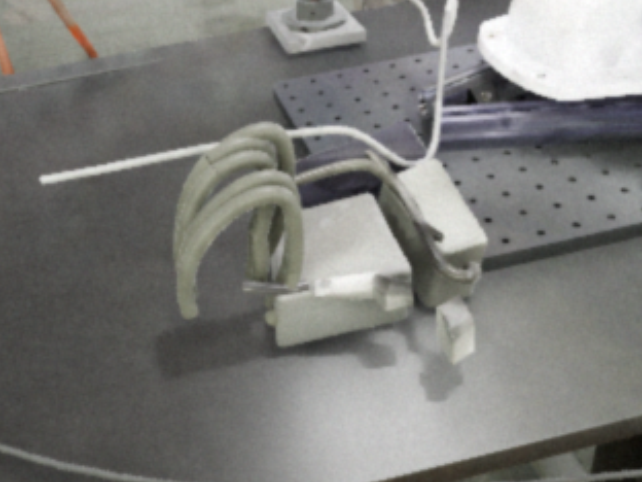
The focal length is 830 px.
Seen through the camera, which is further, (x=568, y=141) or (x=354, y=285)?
(x=568, y=141)

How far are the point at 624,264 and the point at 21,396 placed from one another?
390 mm

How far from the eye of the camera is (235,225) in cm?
61.2

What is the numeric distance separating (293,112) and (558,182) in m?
0.23

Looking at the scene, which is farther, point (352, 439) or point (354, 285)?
point (354, 285)

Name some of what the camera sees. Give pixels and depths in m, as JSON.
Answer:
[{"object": "white cable", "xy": [311, 132], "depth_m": 0.568}]

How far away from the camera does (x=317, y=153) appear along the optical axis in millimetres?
640

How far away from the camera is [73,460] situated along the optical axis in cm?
43.7

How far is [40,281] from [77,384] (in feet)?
0.37

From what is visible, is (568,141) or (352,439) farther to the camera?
(568,141)

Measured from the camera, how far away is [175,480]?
424mm

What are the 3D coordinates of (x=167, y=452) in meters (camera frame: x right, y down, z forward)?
(-0.083, 0.115, 0.440)

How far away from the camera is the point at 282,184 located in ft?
1.48

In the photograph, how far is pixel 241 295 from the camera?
1.794 ft

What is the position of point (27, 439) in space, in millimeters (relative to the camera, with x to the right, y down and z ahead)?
(-165, 112, 450)

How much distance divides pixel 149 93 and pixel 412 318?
39.7 centimetres

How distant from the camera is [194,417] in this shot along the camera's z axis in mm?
461

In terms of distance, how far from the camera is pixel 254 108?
760 mm
